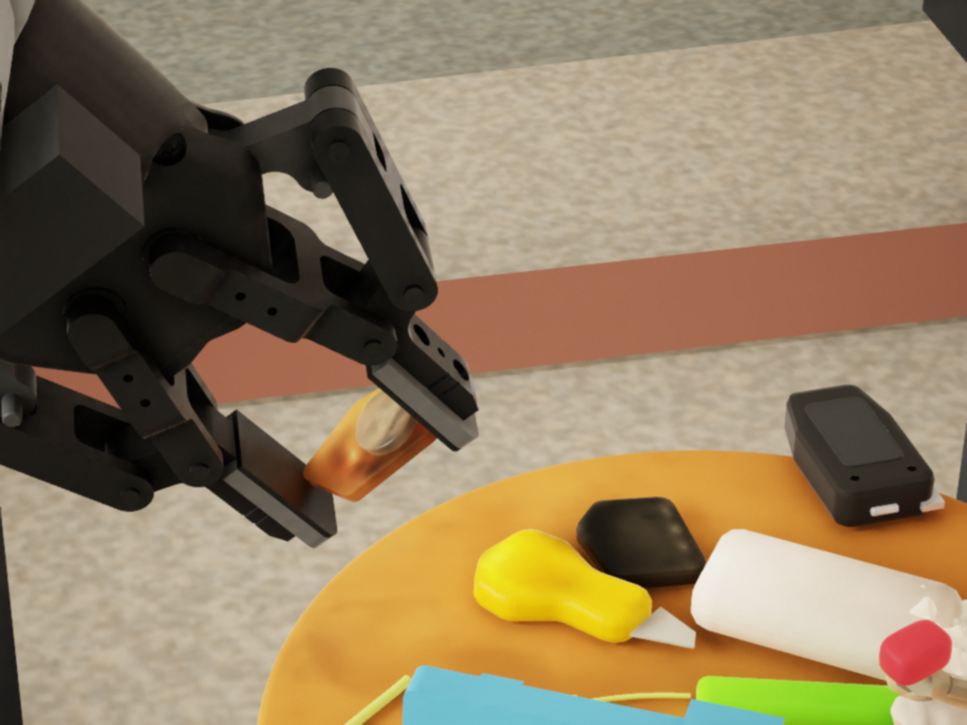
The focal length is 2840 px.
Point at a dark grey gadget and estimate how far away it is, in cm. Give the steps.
Location: (860, 463)
Edges: (812, 488), (900, 428)
Apparent size = √((900 - 812)² + (488 - 428)²) = 107 px
True size ≈ 4.0 cm
Distance from the camera = focal length × true size / apparent size = 2840 × 4.0 / 107 = 106.2 cm
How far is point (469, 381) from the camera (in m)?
0.720
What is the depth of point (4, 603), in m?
1.130
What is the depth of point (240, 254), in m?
0.673
